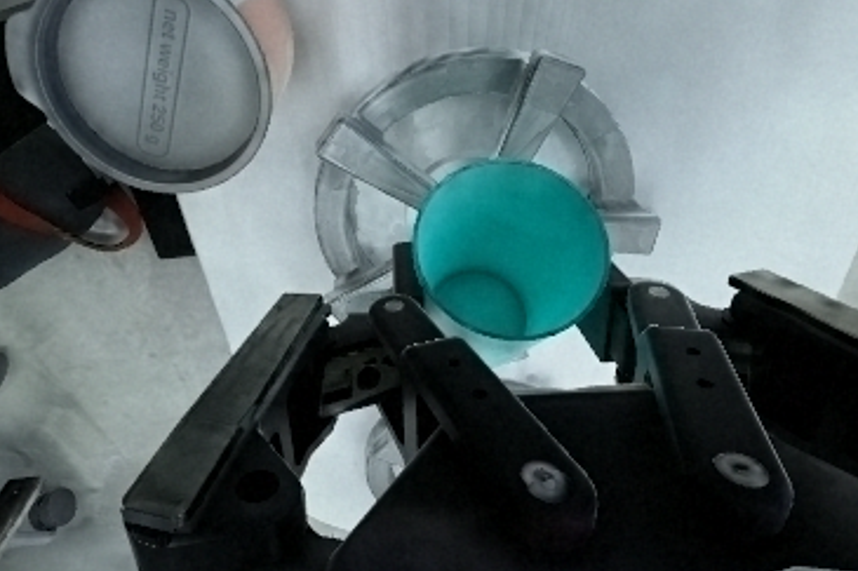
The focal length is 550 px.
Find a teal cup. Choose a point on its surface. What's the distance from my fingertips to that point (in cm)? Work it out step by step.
Where the fingertips would meet: pixel (487, 264), depth ≈ 17.1 cm
Teal cup: pixel (534, 247), depth ≈ 17.2 cm
Forward = object depth − fingertip depth = 17.2 − 17.1 = 0.1 cm
Right of the fingertips ≈ 1.6 cm
Down from the fingertips ≈ -0.5 cm
Straight-line distance = √(forward² + right² + down²) = √(0.1² + 1.6² + (-0.5)²) = 1.7 cm
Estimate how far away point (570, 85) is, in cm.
18.3
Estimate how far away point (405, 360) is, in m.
0.101
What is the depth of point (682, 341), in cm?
9.8
